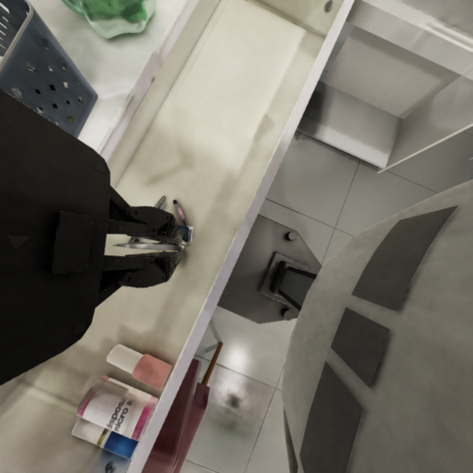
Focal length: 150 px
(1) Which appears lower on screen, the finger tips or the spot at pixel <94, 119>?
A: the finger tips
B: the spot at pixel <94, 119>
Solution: A: the finger tips
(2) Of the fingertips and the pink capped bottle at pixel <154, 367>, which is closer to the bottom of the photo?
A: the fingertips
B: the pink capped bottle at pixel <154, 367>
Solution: B: the pink capped bottle at pixel <154, 367>
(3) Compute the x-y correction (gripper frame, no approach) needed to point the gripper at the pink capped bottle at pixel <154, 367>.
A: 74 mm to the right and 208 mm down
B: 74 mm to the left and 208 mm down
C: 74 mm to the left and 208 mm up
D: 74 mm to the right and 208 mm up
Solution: B: 74 mm to the left and 208 mm down
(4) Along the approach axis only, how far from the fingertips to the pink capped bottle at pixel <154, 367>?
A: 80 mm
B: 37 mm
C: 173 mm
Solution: A: 80 mm
